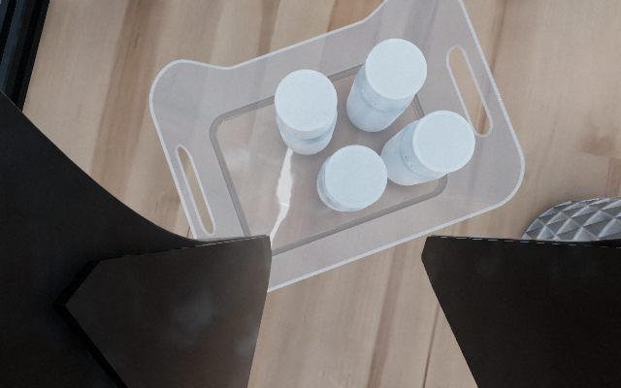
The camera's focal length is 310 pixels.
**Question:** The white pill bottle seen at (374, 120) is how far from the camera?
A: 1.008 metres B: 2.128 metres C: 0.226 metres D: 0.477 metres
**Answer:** C

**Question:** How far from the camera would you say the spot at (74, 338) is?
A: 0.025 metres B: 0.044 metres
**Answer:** A

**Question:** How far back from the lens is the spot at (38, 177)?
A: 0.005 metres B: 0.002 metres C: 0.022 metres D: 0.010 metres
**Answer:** C

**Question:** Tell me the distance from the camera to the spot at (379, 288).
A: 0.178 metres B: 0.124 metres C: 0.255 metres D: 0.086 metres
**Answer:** C

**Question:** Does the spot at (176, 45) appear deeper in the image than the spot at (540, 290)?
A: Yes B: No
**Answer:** A

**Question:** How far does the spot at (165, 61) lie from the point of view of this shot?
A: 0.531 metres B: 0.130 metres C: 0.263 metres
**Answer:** C

